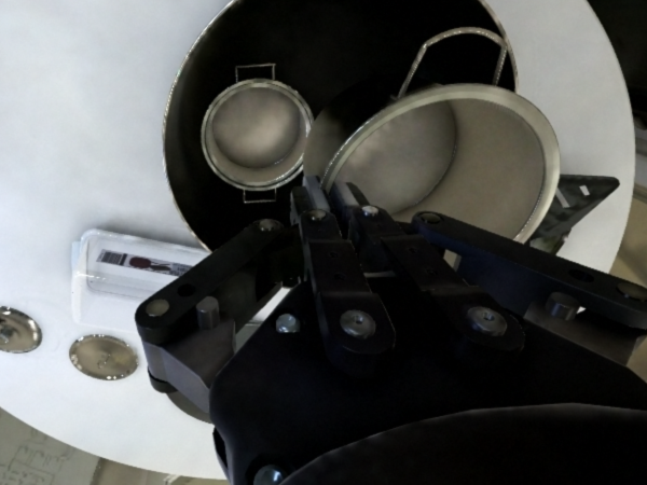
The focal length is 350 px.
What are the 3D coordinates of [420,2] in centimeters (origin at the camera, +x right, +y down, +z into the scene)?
(6.4, -17.9, 26.9)

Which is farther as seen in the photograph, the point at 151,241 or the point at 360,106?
the point at 151,241

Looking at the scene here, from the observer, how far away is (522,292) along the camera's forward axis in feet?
0.369

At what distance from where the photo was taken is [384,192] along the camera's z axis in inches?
9.07

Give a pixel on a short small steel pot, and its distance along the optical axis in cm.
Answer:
(263,154), 33.8 cm

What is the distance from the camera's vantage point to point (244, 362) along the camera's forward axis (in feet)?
0.238

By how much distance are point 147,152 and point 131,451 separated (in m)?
0.583

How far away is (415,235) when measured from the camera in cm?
10.9

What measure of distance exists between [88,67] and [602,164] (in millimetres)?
519

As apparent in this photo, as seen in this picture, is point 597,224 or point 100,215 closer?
point 100,215

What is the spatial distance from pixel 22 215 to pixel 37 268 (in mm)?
77

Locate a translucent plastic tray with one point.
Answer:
(76, 248)

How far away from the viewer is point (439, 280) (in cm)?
9.3

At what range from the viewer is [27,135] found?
272 mm

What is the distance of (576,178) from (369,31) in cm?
23.2

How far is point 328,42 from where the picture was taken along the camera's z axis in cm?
29.7

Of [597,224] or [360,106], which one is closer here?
[360,106]

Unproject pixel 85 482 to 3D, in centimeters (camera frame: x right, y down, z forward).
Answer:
(-104.7, 104.1, 137.9)

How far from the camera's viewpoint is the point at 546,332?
0.092 m
